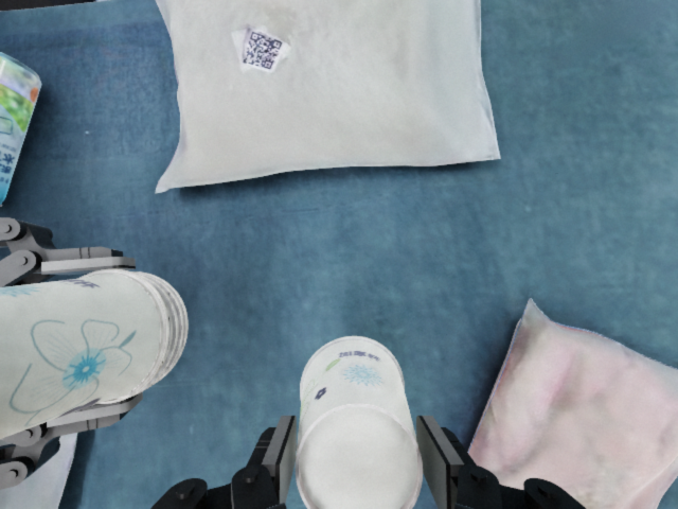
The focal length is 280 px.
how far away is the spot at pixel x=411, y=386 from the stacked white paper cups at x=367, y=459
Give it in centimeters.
18.8 cm
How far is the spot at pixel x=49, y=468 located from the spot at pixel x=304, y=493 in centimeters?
32.1 cm
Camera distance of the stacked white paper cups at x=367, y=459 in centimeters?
12.1 cm
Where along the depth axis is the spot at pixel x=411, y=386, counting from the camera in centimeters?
29.1 cm
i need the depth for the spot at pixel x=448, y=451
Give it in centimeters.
10.8 cm
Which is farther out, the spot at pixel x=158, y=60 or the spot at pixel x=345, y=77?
the spot at pixel x=158, y=60
